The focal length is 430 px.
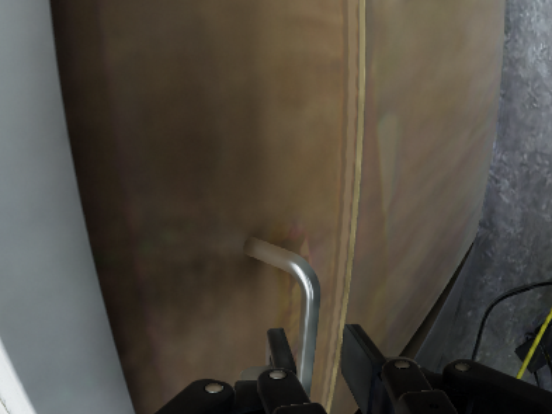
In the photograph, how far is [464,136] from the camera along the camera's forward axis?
0.475 metres

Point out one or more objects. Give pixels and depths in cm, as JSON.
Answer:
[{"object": "cupboard door", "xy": [408, 219], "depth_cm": 35.8}]

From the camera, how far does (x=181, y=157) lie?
14.0 cm

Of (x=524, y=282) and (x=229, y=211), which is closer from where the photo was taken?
(x=229, y=211)

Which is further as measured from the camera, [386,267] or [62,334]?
[386,267]

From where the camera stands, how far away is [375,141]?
26.1cm

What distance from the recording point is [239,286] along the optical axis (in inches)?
7.31

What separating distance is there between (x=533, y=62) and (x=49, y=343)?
871 mm

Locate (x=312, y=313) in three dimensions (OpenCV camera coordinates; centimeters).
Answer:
(1.5, 4.3, 17.0)

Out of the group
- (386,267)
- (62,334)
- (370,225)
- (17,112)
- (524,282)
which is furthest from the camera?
(524,282)

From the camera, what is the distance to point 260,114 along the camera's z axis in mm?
168

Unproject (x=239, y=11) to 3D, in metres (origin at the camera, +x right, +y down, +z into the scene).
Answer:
(-0.011, -0.071, 0.144)

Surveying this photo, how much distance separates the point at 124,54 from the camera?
0.112 meters

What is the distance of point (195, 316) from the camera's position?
0.167 m

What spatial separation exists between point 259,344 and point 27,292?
0.484ft

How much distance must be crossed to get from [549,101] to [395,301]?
58.7cm

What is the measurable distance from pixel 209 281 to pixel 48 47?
0.376 ft

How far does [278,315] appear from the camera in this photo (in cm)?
22.1
